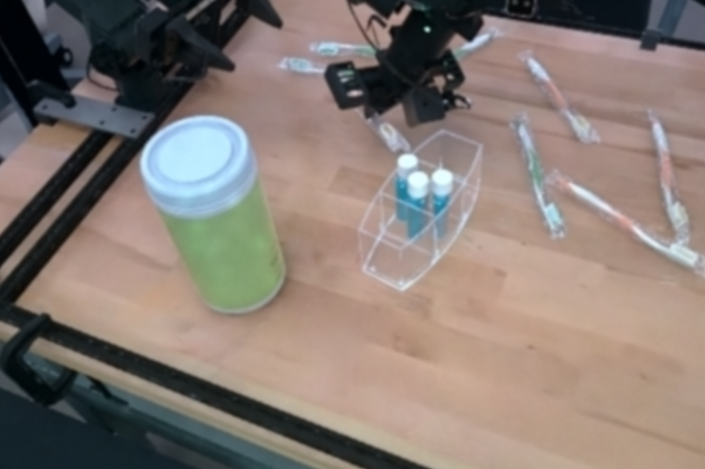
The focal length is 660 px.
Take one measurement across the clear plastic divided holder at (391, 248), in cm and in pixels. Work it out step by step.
Actual size ≈ 19.7 cm
Edges: (375, 276), (467, 139)
Size in the image = √((467 - 375)² + (276 - 139)²) = 165 px
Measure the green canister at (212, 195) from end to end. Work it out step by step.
Actual size ≈ 22.1 cm
Edges: (177, 122), (265, 303)
Size in the image = √((265 - 177)² + (303 - 122)²) = 201 px
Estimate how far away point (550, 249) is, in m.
0.771
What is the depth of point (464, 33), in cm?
69.5
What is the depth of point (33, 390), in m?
0.763
